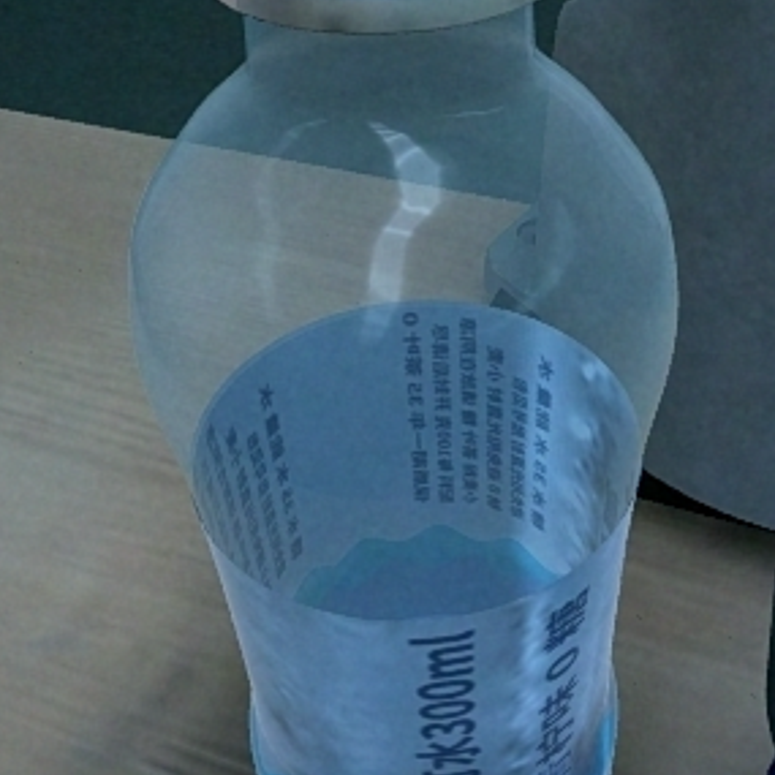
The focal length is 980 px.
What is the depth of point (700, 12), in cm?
17.7
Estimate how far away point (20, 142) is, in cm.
38.0
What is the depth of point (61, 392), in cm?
26.6
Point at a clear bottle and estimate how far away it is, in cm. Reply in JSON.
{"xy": [471, 284], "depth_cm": 8.2}
